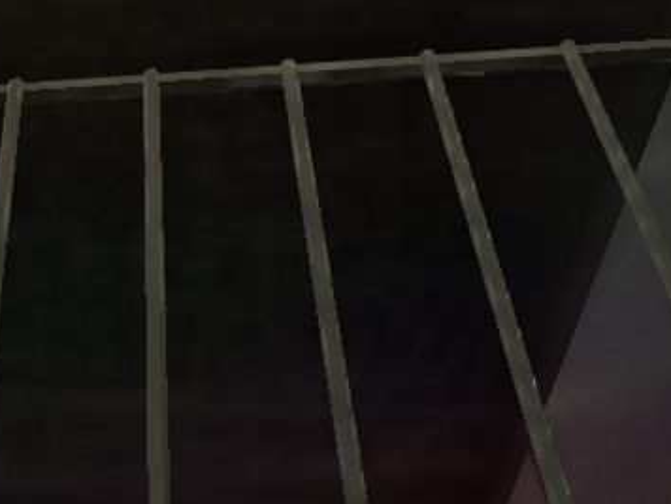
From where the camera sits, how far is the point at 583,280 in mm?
422

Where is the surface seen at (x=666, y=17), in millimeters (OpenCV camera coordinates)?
(96, -70, 324)

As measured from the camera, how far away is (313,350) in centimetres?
43.8

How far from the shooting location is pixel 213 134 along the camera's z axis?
33.5 cm

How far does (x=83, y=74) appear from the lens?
0.308 m

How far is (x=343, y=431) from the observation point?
19.9 cm

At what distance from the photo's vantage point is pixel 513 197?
1.242 ft

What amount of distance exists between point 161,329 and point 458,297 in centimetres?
22.6

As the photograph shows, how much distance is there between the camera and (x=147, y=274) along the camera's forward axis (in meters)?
0.221

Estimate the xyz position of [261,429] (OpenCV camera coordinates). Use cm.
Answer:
(-3.6, 8.2, 48.4)

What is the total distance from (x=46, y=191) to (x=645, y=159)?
19.9cm

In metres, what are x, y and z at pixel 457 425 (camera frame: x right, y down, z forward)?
(0.054, 0.080, 0.499)

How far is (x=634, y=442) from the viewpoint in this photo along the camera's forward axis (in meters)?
0.386

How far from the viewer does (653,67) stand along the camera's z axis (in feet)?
1.112
